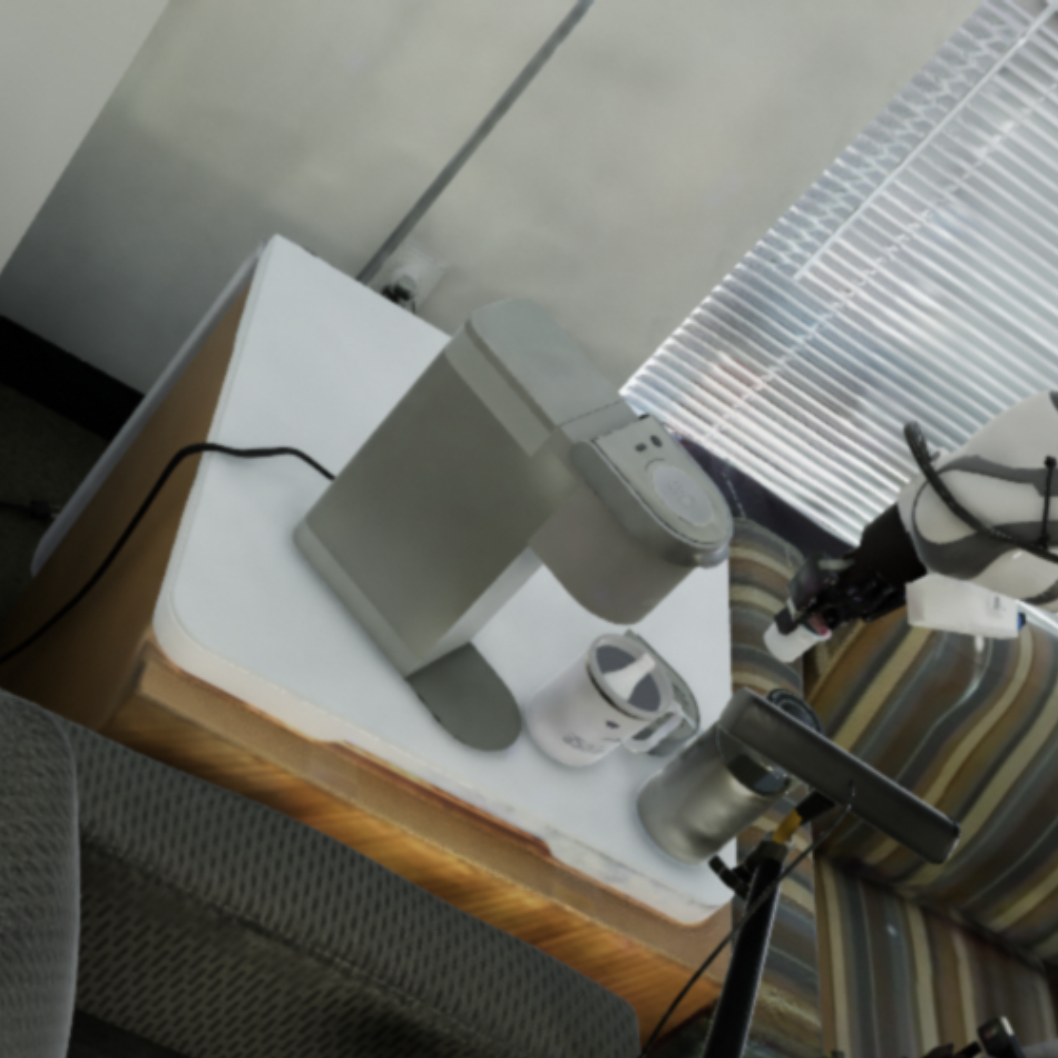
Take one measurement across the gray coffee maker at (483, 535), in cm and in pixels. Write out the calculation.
Physical size ≈ 31.0 cm
Endpoints: (367, 635), (631, 409)
Size in pixels = sqrt((631 - 367)^2 + (635 - 409)^2) = 348 px
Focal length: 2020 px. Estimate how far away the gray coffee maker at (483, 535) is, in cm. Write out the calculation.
Depth = focal length * physical size / size in pixels = 2020 * 31.0 / 348 = 179.9 cm
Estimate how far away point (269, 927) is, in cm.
159.8
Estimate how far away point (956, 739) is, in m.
2.343
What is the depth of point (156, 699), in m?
1.651
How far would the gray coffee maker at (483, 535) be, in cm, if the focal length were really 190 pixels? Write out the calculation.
Depth = focal length * physical size / size in pixels = 190 * 31.0 / 348 = 16.9 cm
